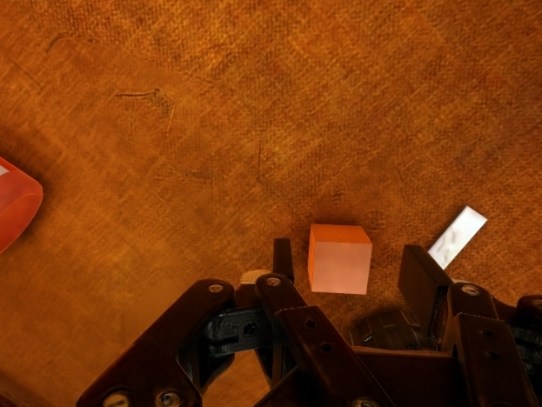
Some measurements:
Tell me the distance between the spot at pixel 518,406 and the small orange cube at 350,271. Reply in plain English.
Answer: They're about 10.2 cm apart.
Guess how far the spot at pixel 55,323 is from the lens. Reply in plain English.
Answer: The camera is 21.7 cm from the spot at pixel 55,323.
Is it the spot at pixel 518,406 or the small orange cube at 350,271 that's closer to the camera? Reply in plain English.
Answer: The closer one is the spot at pixel 518,406.
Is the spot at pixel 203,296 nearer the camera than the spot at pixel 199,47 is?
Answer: Yes.
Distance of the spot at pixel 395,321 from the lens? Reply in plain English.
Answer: Depth: 19.4 cm.
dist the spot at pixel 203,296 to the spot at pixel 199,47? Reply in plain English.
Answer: Straight line: 11.7 cm.
